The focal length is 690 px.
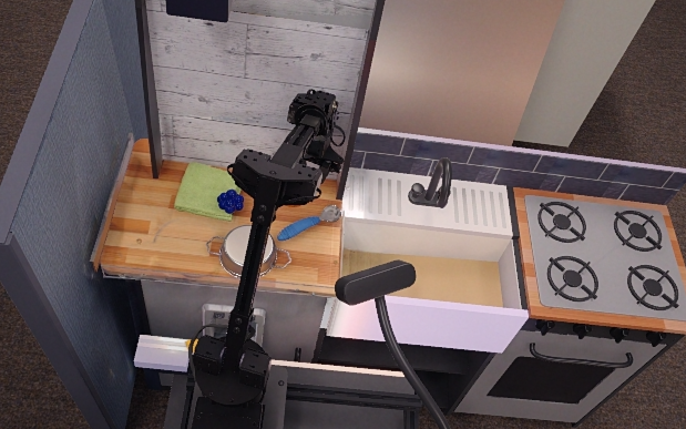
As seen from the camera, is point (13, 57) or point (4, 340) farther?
point (13, 57)

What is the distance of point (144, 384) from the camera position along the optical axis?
155.2 centimetres

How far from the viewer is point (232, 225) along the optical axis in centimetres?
120.1

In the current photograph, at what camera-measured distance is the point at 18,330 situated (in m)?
1.585

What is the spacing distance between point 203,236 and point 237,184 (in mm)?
385

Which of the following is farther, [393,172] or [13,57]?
[13,57]

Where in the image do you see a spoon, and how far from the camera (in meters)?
(290,231), 1.192 meters

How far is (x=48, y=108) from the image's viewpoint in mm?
977

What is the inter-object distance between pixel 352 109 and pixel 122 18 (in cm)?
49.3

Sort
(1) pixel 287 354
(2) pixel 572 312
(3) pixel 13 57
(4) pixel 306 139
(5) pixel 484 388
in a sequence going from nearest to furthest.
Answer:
1. (4) pixel 306 139
2. (2) pixel 572 312
3. (1) pixel 287 354
4. (5) pixel 484 388
5. (3) pixel 13 57

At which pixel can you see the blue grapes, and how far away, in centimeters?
[224,200], 118.9 centimeters

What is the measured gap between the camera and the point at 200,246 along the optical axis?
3.827ft

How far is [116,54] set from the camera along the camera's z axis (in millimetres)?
1272

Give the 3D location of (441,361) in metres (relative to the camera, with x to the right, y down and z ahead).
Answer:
(0.209, 0.313, 1.469)

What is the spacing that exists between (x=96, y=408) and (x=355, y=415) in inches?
20.22

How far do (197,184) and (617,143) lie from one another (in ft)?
5.053

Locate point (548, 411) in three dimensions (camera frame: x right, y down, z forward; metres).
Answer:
(0.463, 0.446, 1.564)

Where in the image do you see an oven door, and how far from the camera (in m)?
[536,379], 1.435 m

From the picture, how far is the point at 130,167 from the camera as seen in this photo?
1.244 m

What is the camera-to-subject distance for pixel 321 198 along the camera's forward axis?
49.75 inches
